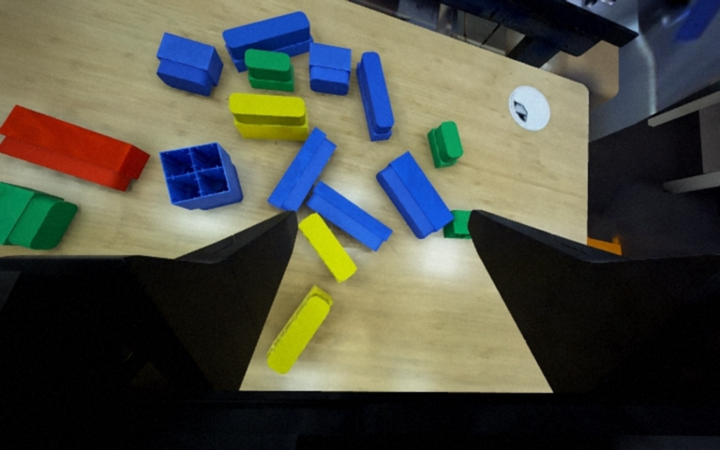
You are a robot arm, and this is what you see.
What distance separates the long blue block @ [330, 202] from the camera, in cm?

31.1 cm

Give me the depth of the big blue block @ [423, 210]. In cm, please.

33.5 cm

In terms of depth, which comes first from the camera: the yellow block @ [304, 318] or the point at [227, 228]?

The yellow block @ [304, 318]

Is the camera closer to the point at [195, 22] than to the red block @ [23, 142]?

No

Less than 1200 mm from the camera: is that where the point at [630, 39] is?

Yes

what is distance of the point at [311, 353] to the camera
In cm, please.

31.2 cm

